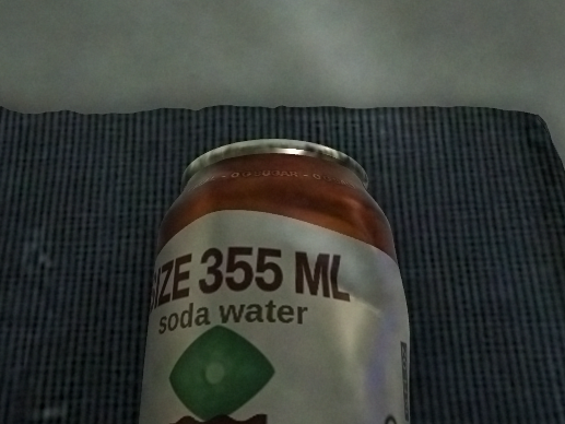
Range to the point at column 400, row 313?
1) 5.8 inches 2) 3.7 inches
1
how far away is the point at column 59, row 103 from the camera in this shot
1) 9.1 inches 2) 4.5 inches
1
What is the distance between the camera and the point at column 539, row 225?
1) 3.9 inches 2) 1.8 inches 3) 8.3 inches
3
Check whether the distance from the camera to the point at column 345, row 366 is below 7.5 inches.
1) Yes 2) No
1
